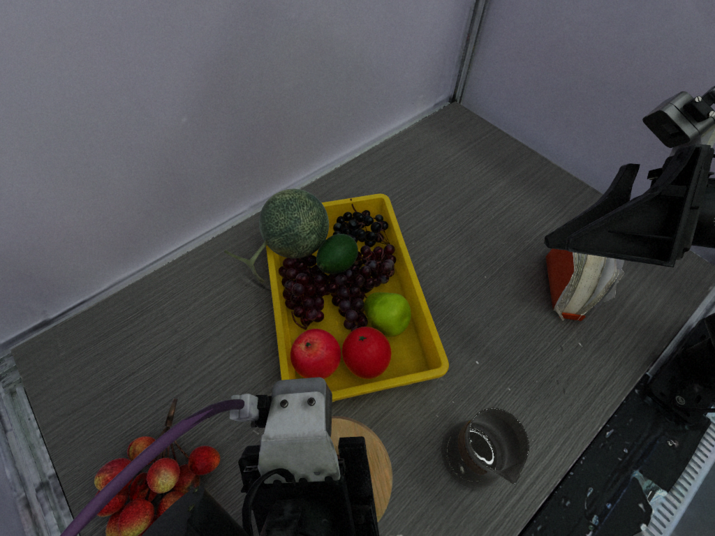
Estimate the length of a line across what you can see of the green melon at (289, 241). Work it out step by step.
Real size ≈ 10.5 cm
Edge pixels: (259, 215), (307, 256)
Size in pixels = √((307 − 259)² + (256 − 215)²) = 63 px
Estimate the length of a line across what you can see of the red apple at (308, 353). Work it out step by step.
Real size ≈ 7.7 cm
Edge pixels: (290, 353), (340, 353)
Size in pixels = 340 − 290 = 50 px
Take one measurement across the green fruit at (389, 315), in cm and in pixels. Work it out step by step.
Real size ≈ 7.4 cm
Edge pixels: (366, 315), (411, 315)
Size in pixels = 411 − 366 = 45 px
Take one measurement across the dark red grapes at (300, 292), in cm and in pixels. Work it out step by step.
Real size ≈ 7.9 cm
Edge pixels: (282, 296), (326, 288)
Size in pixels = √((326 − 282)² + (296 − 288)²) = 45 px
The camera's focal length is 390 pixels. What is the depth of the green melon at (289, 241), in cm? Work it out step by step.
Depth = focal length × real size ÷ size in pixels = 390 × 10.5 ÷ 63 = 65.0 cm
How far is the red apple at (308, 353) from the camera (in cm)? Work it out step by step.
Depth = focal length × real size ÷ size in pixels = 390 × 7.7 ÷ 50 = 60.1 cm
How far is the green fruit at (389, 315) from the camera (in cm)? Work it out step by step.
Depth = focal length × real size ÷ size in pixels = 390 × 7.4 ÷ 45 = 64.1 cm
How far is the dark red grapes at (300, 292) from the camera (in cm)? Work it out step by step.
Depth = focal length × real size ÷ size in pixels = 390 × 7.9 ÷ 45 = 68.5 cm
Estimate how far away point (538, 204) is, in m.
0.842
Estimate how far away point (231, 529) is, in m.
0.213
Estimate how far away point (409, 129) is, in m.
0.976
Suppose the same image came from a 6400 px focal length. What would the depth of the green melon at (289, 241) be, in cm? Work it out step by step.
Depth = focal length × real size ÷ size in pixels = 6400 × 10.5 ÷ 63 = 1066.7 cm
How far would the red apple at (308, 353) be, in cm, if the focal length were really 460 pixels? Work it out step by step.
Depth = focal length × real size ÷ size in pixels = 460 × 7.7 ÷ 50 = 70.8 cm
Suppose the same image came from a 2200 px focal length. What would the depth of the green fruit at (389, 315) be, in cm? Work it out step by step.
Depth = focal length × real size ÷ size in pixels = 2200 × 7.4 ÷ 45 = 361.8 cm
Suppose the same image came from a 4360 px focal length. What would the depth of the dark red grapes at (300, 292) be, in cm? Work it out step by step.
Depth = focal length × real size ÷ size in pixels = 4360 × 7.9 ÷ 45 = 765.4 cm
